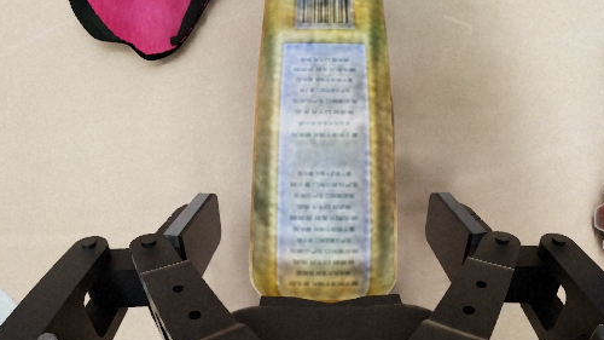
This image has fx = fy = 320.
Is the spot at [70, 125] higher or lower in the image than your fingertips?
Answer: higher
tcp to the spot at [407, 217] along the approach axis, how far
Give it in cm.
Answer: roughly 3.8 centimetres
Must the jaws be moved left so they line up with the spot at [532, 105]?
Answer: no
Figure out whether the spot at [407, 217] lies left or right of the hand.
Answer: right
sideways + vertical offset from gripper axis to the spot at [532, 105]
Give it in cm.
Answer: right: 14.7 centimetres; up: 3.6 centimetres
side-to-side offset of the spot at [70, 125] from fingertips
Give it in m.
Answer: left: 0.183 metres
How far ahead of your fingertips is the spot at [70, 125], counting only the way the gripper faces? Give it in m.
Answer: roughly 0.064 metres
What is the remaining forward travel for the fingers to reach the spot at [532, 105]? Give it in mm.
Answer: roughly 68 millimetres
